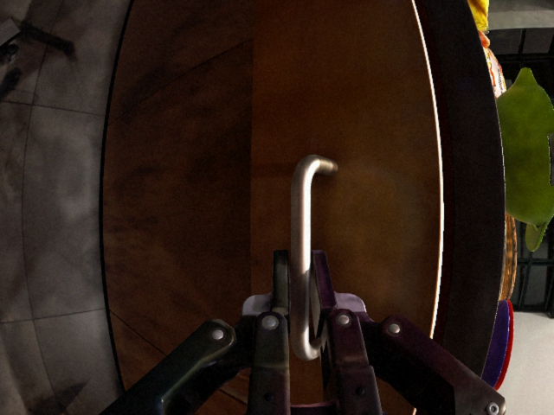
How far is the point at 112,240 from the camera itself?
61.7 cm

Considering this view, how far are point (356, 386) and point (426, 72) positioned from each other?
0.451 feet

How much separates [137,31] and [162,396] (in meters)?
0.827

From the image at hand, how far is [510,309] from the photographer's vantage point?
27.5 centimetres

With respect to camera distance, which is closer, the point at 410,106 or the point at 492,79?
the point at 410,106

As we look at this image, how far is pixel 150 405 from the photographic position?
0.209ft

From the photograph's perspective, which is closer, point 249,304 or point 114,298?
point 249,304

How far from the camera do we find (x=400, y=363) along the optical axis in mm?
95

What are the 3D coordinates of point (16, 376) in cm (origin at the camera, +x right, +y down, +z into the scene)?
(-75.3, 48.8, 46.1)

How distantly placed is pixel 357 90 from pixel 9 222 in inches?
33.45

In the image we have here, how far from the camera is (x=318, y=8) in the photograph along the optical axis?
152 mm

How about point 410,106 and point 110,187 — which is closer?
point 410,106

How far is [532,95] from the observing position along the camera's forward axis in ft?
0.707

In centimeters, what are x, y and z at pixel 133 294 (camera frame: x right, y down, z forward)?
(-31.1, 18.9, 54.3)

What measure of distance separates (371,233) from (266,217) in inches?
2.69

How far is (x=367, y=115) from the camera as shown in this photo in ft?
0.448

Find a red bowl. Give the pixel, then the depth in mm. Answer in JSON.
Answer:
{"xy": [507, 356], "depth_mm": 239}

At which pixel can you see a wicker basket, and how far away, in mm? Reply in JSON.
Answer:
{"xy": [508, 233], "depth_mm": 398}

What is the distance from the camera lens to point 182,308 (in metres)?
0.423
